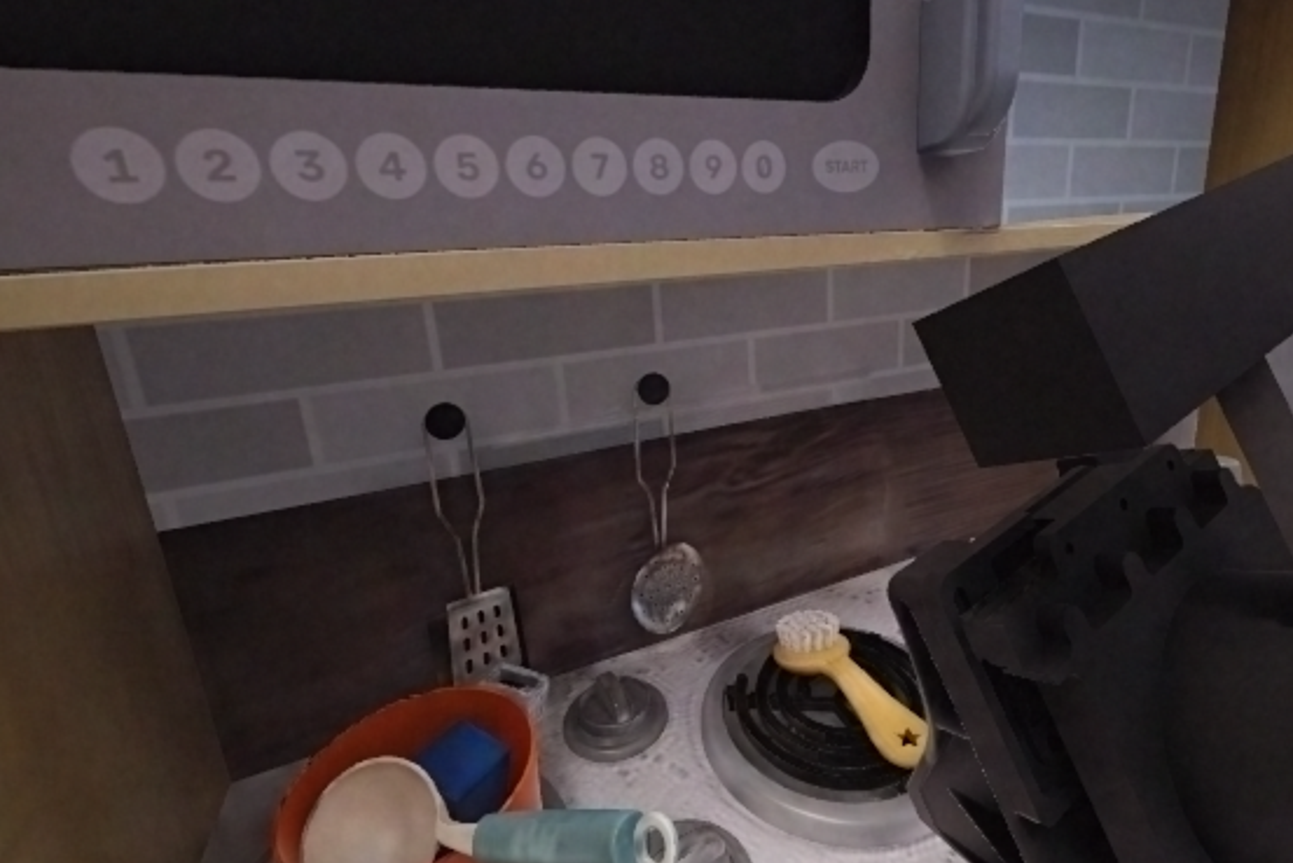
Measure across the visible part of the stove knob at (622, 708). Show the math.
Physical span ≈ 3.8 cm
Endpoints: (580, 698), (648, 715)
Apparent span = √((648 - 580)² + (715 - 698)²) = 70 px
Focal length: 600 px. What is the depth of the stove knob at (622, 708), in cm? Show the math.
Distance = focal length × physical span / apparent span = 600 × 3.8 / 70 = 32.6 cm
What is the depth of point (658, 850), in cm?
23.5
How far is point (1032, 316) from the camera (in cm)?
7.8
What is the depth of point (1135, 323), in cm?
7.6
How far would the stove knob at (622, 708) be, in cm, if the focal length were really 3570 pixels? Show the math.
Distance = focal length × physical span / apparent span = 3570 × 3.8 / 70 = 193.8 cm
